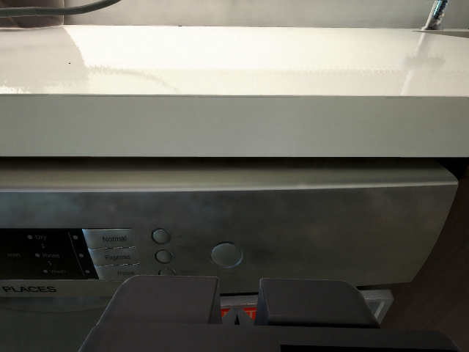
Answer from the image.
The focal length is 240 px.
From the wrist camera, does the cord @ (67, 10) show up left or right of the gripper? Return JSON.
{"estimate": "left"}
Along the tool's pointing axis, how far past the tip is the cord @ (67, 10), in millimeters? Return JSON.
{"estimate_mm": 226}
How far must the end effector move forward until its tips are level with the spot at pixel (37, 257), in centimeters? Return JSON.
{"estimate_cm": 2.1}
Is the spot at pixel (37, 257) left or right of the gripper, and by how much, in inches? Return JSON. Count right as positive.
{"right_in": -5.2}
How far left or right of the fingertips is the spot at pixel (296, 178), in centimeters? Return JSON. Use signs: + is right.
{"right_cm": 3.7}
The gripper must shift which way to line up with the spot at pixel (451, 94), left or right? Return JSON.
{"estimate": "right"}
